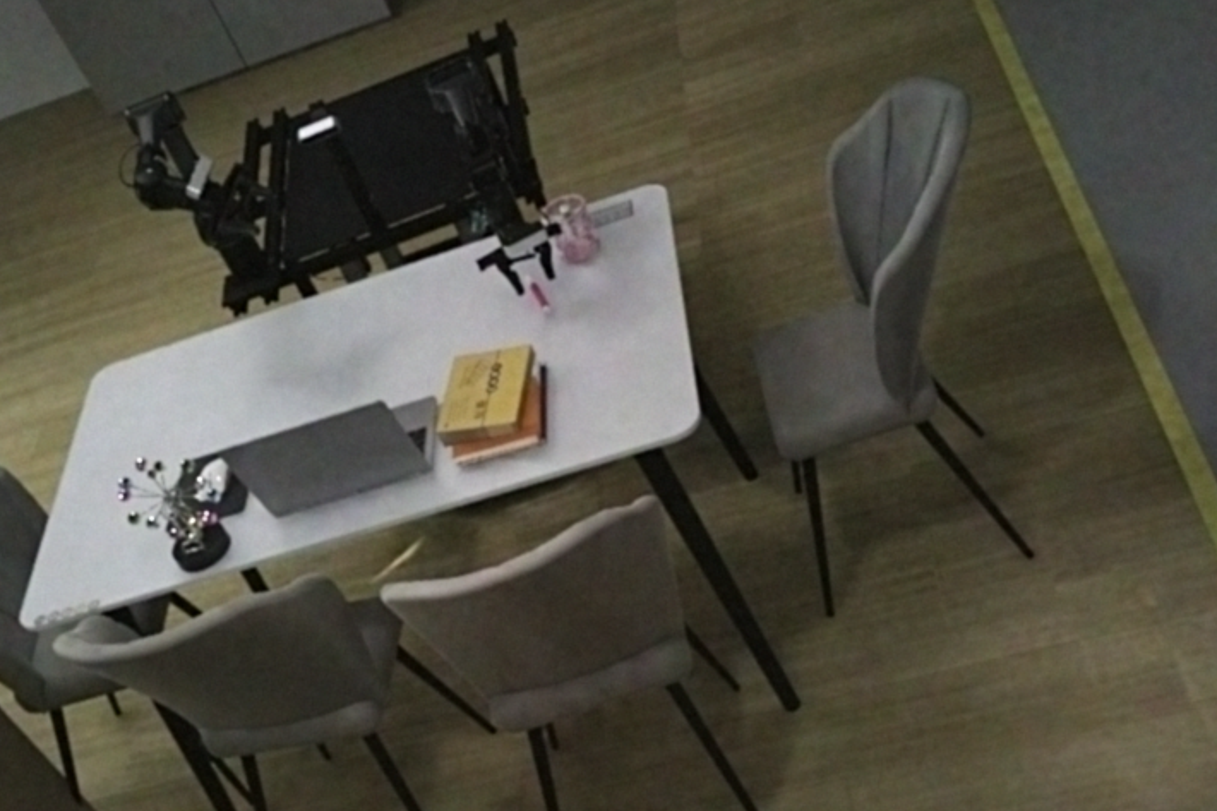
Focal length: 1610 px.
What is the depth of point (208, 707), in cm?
270.5
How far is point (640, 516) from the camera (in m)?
2.36
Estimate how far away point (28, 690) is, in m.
3.13
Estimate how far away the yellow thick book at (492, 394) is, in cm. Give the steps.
Physical size ≈ 15.0 cm
Edges: (442, 403), (529, 388)
Size in the image = √((529 − 442)² + (403 − 388)²) = 88 px
Distance from the camera = focal length × physical size / size in the image = 1610 × 15.0 / 88 = 274.4 cm
